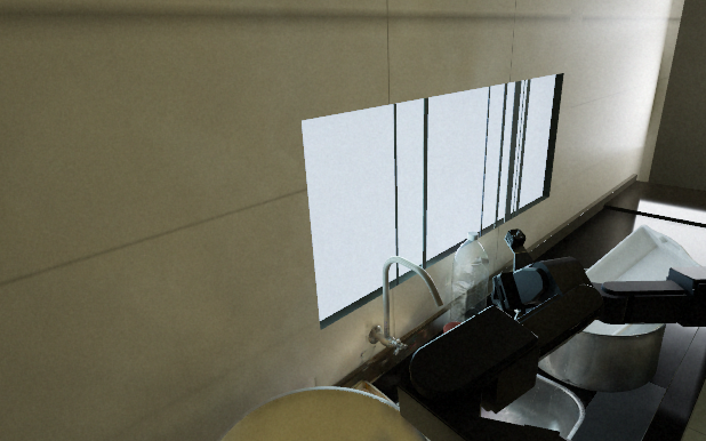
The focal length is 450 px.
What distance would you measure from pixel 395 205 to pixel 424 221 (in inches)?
5.71

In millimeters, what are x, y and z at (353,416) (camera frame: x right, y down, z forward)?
(2, 409, 929)

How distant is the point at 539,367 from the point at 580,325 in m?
0.68

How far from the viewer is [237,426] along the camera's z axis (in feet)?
2.77

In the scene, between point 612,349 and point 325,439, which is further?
point 612,349

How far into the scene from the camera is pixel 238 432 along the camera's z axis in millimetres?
850

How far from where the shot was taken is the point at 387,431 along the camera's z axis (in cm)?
89.3

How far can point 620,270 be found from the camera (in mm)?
1300

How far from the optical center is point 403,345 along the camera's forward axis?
113.4 centimetres

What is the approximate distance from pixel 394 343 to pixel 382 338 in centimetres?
3.9

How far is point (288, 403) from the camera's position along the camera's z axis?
2.998 feet

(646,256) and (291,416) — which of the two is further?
(646,256)

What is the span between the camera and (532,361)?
0.57 meters

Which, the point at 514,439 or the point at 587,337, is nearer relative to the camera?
the point at 514,439

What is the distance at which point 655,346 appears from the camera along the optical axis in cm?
109.3

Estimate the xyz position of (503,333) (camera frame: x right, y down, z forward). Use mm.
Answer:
(194, 145, 574)

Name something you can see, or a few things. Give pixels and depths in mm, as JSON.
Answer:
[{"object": "metal water tap", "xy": [377, 335], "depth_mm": 1182}, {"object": "clear plastic bottle", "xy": [467, 274], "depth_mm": 1289}]
